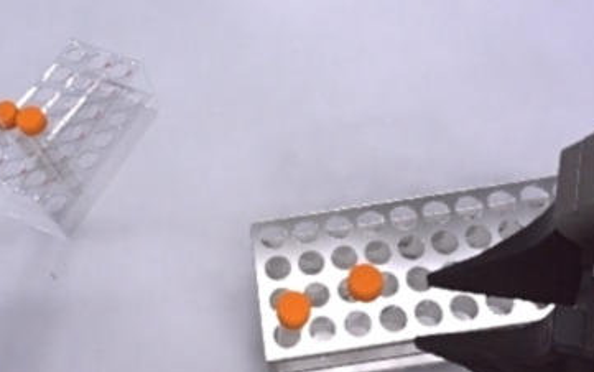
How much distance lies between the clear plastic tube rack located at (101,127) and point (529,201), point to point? ~0.365 m
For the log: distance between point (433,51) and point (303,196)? approx 0.200 m
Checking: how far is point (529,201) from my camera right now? 0.532 m from the camera.
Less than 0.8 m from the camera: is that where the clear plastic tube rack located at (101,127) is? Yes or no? yes
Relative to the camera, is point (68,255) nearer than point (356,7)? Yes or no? yes
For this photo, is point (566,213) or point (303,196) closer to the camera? Point (566,213) is in front.
